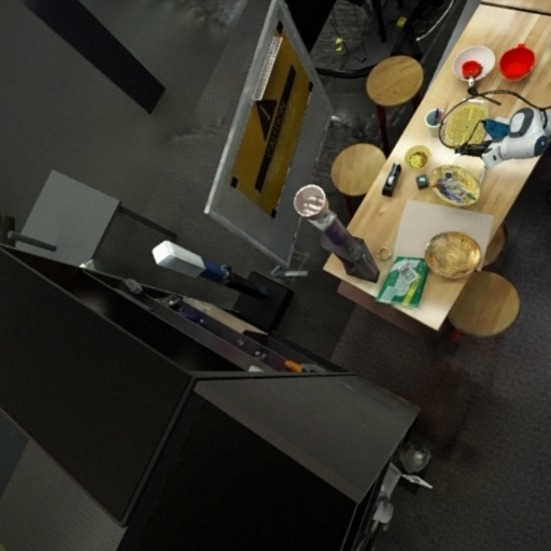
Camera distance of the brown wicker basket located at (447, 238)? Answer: It's roughly 6 ft from the lens.
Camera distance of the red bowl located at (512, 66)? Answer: It's roughly 7 ft from the lens.
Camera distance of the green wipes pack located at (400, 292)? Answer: It's roughly 6 ft from the lens.
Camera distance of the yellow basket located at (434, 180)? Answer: It's roughly 7 ft from the lens.
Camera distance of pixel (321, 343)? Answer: It's roughly 10 ft from the lens.
